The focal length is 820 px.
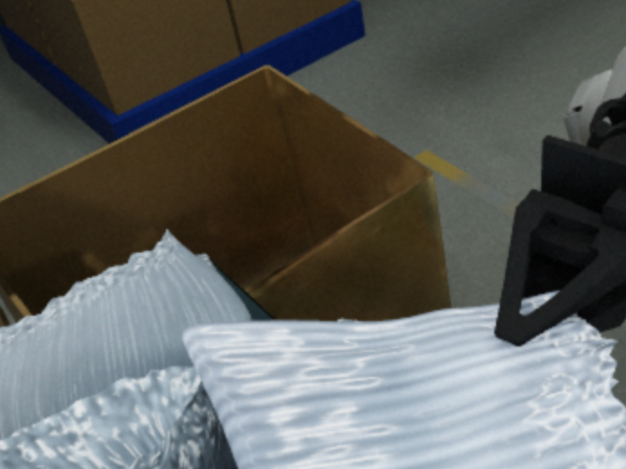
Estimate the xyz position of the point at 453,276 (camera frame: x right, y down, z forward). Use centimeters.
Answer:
(35.5, 10.7, 204.9)

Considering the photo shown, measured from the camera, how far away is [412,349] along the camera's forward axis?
39.8 centimetres

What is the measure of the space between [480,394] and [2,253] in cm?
114.5

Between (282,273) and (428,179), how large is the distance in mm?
261

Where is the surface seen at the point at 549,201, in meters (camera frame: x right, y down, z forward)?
(0.122, -0.017, 0.418)

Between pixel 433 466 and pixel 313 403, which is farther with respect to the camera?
pixel 313 403

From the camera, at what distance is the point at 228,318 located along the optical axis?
727 millimetres

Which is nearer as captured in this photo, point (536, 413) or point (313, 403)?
point (536, 413)

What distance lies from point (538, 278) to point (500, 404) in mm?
100

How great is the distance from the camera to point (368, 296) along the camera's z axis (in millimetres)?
1223

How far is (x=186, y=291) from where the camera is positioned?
748mm

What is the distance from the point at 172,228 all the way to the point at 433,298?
50.9 cm

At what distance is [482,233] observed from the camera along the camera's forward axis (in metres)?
2.152

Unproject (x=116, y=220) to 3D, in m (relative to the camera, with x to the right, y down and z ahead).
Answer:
(-0.337, -0.022, 1.453)

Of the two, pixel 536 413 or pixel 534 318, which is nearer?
pixel 536 413

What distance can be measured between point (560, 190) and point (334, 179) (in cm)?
106.9

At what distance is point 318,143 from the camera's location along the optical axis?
4.833 feet

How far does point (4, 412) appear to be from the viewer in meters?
0.688

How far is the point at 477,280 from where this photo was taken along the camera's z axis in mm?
2026

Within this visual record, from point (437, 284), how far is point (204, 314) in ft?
2.171

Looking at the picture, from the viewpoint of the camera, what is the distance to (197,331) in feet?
1.342
